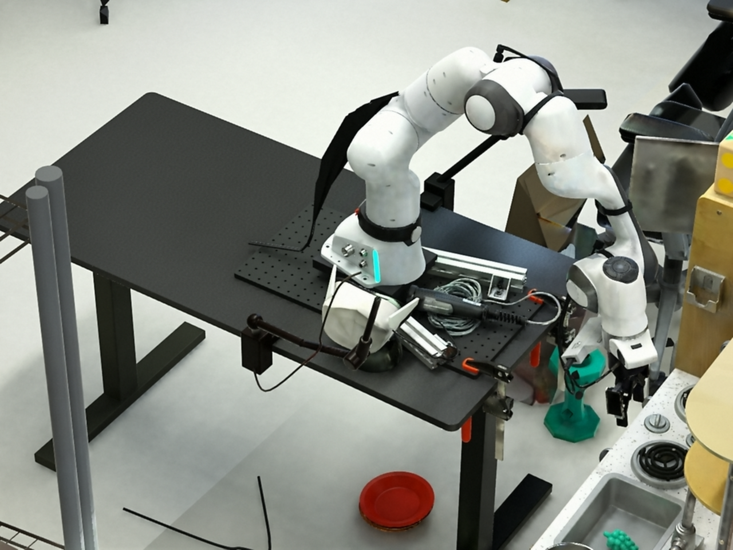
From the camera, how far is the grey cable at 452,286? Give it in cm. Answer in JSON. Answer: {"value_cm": 442}
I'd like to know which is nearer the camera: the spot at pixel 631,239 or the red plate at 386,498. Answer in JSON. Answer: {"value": "spot at pixel 631,239"}
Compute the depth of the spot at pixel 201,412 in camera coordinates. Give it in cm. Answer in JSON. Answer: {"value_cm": 520}
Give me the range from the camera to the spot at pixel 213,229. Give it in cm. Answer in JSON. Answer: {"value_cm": 462}
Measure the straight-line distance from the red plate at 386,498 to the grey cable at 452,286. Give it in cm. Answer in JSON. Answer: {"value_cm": 73}
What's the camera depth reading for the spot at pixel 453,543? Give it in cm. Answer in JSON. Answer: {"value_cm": 486}
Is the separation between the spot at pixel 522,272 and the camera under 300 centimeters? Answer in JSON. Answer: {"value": false}
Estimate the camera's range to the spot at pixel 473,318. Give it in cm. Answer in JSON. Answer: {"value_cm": 434}
